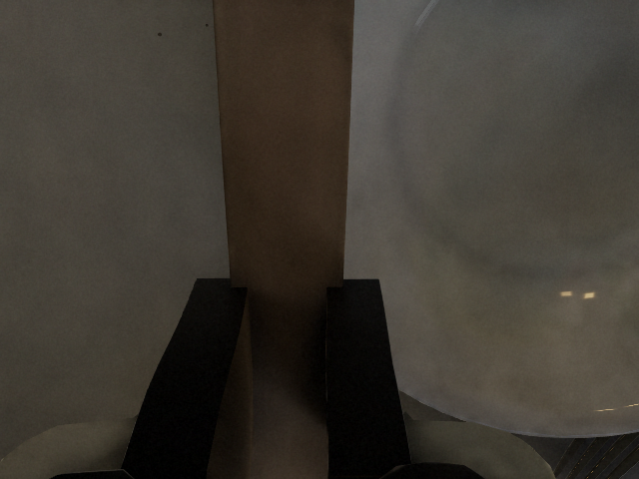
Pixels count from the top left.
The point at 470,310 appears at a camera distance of 17.1 centimeters.
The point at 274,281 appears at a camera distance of 8.6 centimeters.
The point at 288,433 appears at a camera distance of 9.5 centimeters.
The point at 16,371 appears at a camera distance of 19.0 centimeters.
